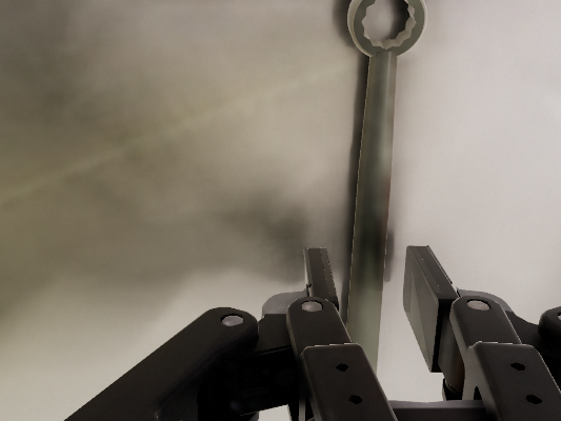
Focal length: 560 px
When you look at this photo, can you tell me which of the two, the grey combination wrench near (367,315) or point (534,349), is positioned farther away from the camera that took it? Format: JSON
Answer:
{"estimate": "grey combination wrench near (367,315)"}
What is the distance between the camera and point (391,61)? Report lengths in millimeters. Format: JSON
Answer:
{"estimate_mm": 159}
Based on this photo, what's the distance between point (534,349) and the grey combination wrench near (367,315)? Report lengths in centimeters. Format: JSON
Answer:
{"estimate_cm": 8.5}
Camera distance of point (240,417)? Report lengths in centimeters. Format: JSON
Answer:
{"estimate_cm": 12.6}
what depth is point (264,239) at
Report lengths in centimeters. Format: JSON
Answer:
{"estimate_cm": 18.5}
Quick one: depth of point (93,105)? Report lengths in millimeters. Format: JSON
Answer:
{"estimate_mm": 170}
